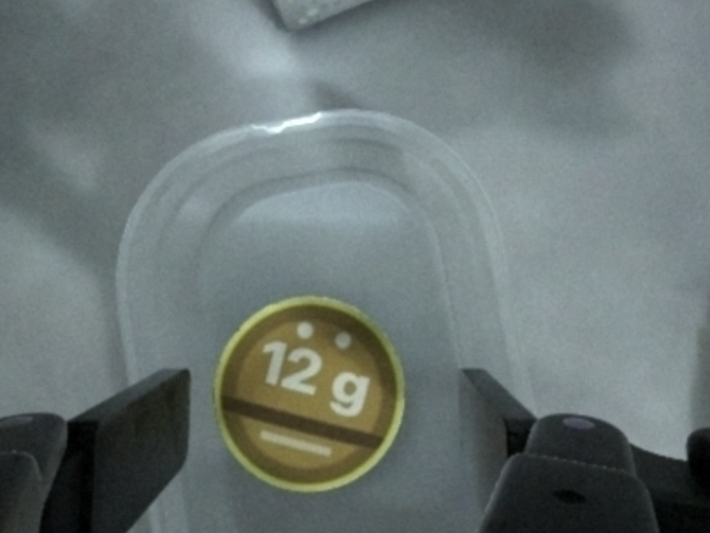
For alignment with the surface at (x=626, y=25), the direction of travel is right.
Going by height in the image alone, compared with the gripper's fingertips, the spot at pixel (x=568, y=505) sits lower.
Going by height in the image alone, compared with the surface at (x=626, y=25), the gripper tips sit lower.
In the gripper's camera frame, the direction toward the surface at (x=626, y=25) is up.
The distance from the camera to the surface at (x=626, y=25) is 6.6 inches.
